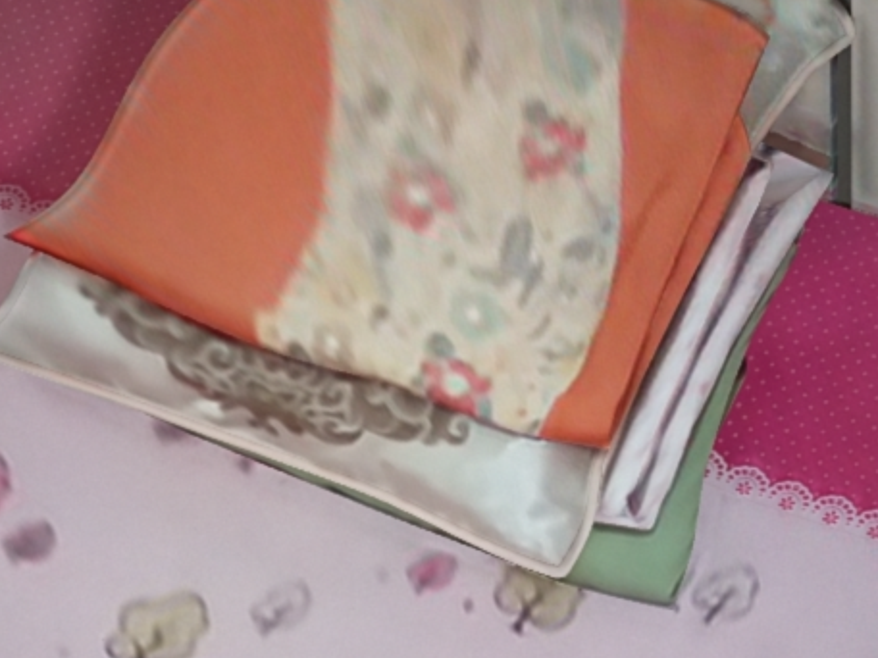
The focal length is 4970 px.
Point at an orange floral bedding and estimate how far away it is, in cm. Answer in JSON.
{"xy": [426, 199], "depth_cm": 386.3}
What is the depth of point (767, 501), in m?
4.029
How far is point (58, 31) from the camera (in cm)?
433.5
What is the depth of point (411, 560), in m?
4.032
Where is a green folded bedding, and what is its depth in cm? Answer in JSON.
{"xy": [661, 574], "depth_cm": 397.4}
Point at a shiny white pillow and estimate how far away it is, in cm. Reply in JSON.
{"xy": [124, 339], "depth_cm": 394.2}
